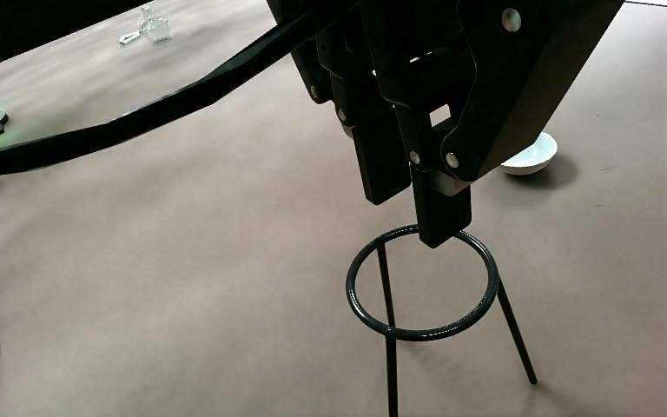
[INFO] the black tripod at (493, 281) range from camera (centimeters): 24
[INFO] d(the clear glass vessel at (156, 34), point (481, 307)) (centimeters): 121
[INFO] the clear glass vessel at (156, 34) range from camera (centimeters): 121
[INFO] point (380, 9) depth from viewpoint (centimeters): 13
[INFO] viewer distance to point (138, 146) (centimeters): 79
